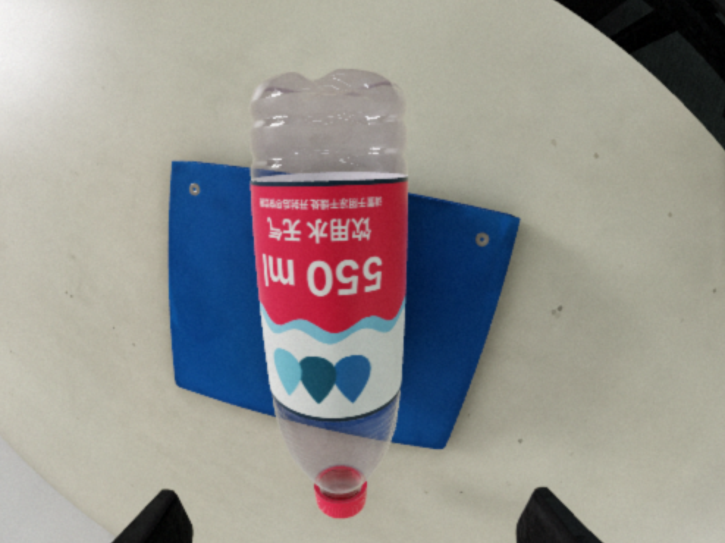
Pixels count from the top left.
what correction lines the end effector up with the water bottle at column 354, row 338? horizontal and vertical
[A] right 0.000 metres, then up 0.032 metres
[B] right 0.000 metres, then down 0.032 metres
[A] right 0.000 metres, then up 0.032 metres
what correction lines the end effector up with pixel column 201, row 259? horizontal and vertical
[A] right 0.086 metres, then up 0.041 metres
[B] left 0.086 metres, then down 0.041 metres
[C] right 0.086 metres, then down 0.041 metres
[D] left 0.086 metres, then up 0.041 metres
[D] left 0.086 metres, then up 0.041 metres
how far is the water bottle at column 354, row 338 in front of gripper along the direction its pointing
[A] 0.094 metres
[B] 0.058 metres
[B] 0.058 metres
Could you work out how far sideways the hand must move to line up with pixel column 394, row 504?
[A] left 0.032 metres
[B] right 0.032 metres
[B] right 0.032 metres
How far apart sideways are the gripper tips and pixel column 658, row 333, and in what direction?
[A] right 0.209 metres
[B] left 0.209 metres
[A] right 0.209 metres
Forward distance along the approach axis, fingertips to pixel column 201, row 259?
[A] 0.130 metres
[B] 0.272 metres
[A] 0.130 metres
